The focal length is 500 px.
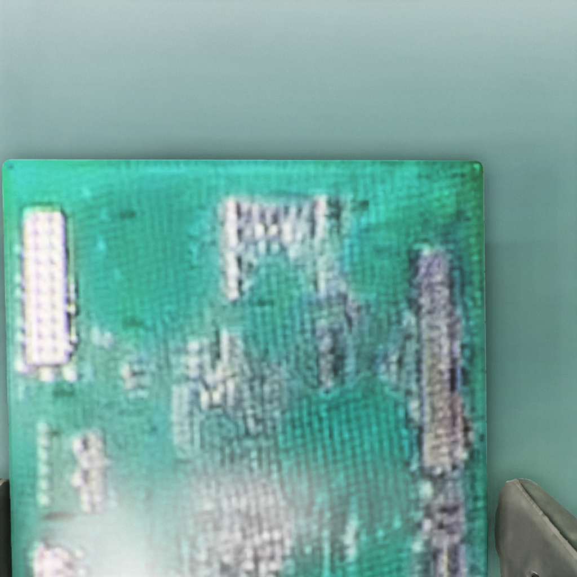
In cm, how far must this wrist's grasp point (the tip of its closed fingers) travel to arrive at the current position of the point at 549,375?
7.0

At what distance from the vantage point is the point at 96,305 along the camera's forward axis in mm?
88

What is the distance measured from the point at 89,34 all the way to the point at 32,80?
0.050 feet

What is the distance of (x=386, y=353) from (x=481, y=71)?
6.8cm

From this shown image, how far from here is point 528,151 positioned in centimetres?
11.3

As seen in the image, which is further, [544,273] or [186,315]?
[544,273]

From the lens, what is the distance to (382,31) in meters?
0.110

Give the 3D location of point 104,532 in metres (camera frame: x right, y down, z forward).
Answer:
(-0.033, 0.043, 0.089)

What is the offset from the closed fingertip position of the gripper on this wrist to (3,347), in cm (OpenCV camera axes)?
(-5.5, -2.8, 0.8)

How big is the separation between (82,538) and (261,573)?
0.032 m

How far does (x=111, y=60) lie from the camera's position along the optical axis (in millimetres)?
105

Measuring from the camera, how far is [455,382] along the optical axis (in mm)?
93

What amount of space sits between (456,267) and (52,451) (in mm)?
80

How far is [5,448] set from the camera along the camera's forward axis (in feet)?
0.343

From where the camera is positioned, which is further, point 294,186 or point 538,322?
point 538,322

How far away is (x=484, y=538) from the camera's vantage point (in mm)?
94

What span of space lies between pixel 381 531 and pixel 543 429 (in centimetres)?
4.8

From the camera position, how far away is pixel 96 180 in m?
0.088

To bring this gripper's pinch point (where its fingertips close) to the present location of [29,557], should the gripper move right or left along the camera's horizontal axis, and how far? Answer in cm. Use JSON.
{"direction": "left", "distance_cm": 4.1}

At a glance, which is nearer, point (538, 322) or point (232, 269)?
point (232, 269)

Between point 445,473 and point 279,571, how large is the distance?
3.6 cm

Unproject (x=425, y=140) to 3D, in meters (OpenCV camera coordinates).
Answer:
(0.030, -0.033, 0.111)

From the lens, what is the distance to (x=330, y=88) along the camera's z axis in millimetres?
109

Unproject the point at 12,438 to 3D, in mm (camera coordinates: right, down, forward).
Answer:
(-48, 26, 87)
